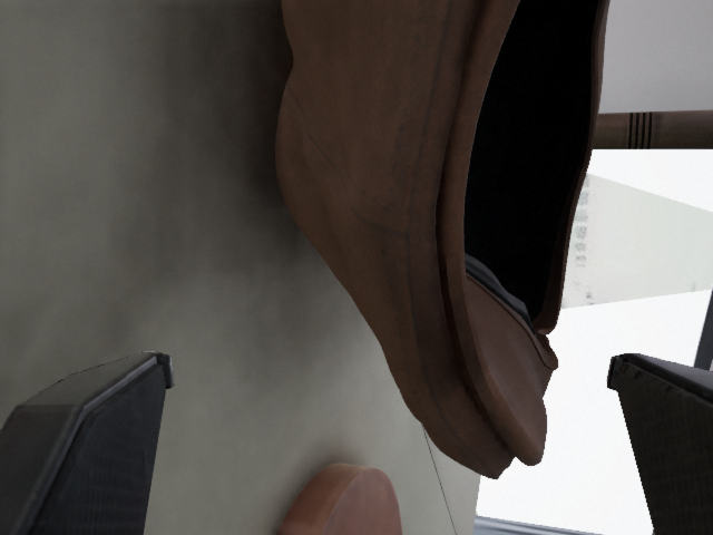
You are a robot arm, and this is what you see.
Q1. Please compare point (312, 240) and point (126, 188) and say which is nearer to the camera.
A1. Point (126, 188)

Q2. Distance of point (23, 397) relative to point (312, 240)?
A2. 8.8 cm

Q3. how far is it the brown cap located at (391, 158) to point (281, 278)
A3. 12.2 cm

